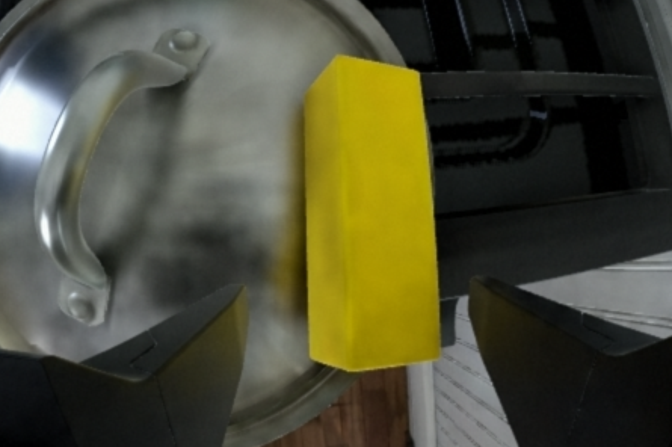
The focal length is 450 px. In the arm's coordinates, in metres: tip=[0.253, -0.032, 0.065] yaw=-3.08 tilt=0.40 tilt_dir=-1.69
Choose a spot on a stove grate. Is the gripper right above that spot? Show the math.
Stove grate: at (588, 225)
Where the gripper would land: (348, 295)
Offset right in the image ≈ 0.097 m
Offset up in the image ≈ 0.019 m
Image right, in the arm's axes = (cos(yaw), sin(yaw)) = (cos(-3.08), sin(-3.08)) = (-0.998, -0.062)
Image up, in the arm's axes = (-sin(yaw), cos(yaw)) = (0.062, -0.998)
Move = offset right × image right + offset up × image up = 0.097 × (-0.998, -0.062) + 0.019 × (0.062, -0.998) = (-0.096, -0.025) m
Target = tip + move = (0.253, -0.032) + (-0.096, -0.025) = (0.157, -0.057) m
Distance to move = √((-0.096)² + (-0.025)²) = 0.099 m
Lined up (within 0.02 m)? 0.099 ≥ 0.02, so no
